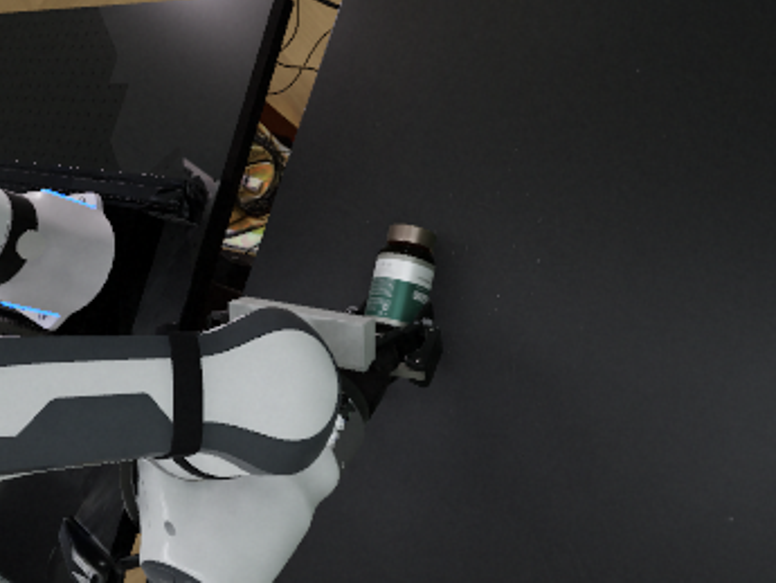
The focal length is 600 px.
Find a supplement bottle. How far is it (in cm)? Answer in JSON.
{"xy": [394, 280], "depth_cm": 62.5}
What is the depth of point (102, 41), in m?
1.035
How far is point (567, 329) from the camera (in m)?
0.614
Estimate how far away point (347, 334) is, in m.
0.465
